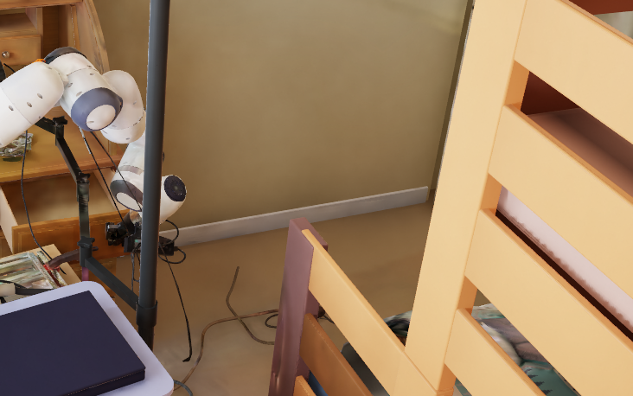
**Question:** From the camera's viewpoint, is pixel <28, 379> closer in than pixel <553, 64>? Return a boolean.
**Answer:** False

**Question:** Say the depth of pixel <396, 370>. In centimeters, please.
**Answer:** 222cm.

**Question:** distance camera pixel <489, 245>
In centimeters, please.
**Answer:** 186cm.

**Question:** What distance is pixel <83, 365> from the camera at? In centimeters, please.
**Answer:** 200cm.

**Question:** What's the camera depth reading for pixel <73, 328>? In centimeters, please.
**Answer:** 209cm.

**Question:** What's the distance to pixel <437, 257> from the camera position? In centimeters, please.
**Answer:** 201cm.

